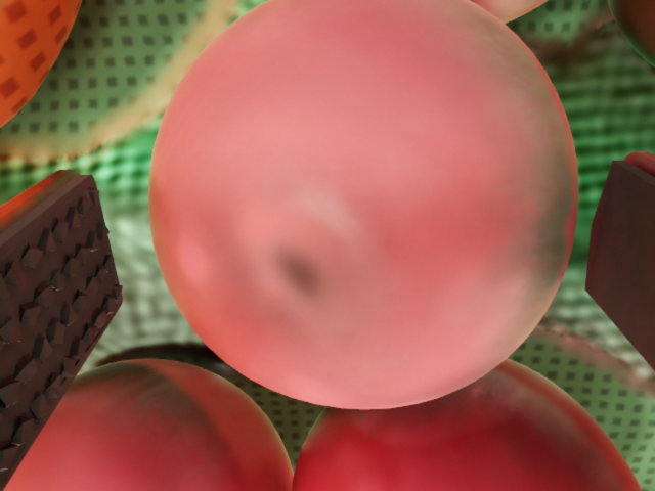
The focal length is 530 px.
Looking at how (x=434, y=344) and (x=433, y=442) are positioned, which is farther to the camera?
(x=433, y=442)

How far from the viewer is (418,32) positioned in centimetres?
7.5

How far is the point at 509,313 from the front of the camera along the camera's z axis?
0.259 ft

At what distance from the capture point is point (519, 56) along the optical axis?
0.263 feet

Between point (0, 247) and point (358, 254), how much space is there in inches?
1.71

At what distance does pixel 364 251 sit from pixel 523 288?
0.085 feet

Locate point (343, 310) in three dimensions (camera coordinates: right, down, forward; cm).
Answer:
(0.2, 0.9, 7.5)

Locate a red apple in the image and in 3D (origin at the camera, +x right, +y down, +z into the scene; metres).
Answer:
(386, 239), at (0.008, -0.001, 0.070)

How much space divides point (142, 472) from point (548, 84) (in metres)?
0.108

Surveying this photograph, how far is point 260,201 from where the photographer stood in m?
0.073

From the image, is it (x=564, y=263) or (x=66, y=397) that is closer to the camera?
(x=564, y=263)

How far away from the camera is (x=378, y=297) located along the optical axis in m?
0.072

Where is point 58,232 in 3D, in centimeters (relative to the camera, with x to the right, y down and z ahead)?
(-3.7, -0.2, 7.3)

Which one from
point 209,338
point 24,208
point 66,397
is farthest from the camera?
point 66,397

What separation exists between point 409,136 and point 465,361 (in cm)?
3.6

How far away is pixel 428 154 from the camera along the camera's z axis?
0.069m

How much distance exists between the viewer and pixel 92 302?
8.4 cm

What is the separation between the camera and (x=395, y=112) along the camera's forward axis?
70 mm
